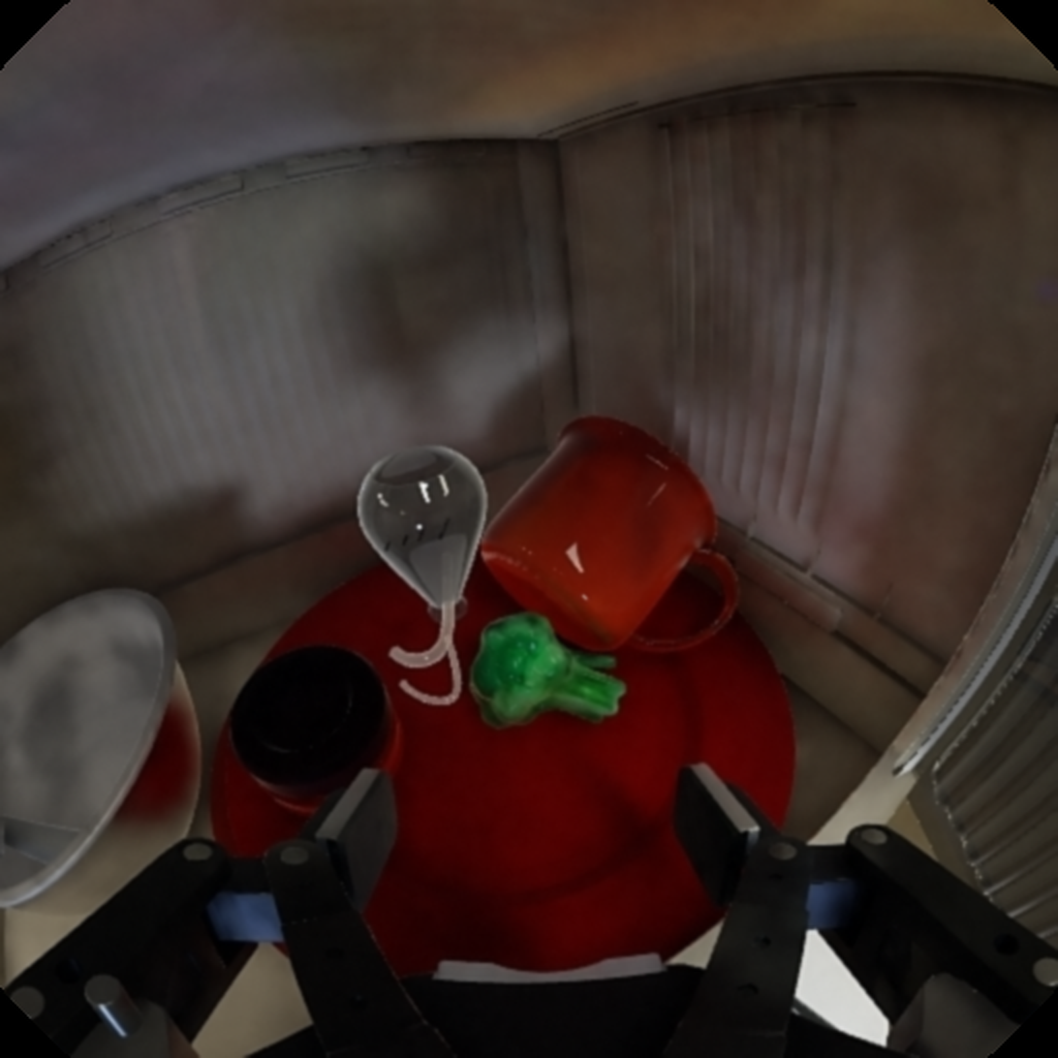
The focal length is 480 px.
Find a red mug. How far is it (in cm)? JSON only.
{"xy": [598, 538], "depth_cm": 17.6}
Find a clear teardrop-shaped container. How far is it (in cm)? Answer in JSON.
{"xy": [412, 505], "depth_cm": 19.9}
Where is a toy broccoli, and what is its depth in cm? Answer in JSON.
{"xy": [517, 689], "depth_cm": 17.1}
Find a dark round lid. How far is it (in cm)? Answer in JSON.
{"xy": [304, 701], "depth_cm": 16.6}
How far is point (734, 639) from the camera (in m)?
0.211
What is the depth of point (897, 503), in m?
0.140
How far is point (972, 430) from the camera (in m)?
0.105
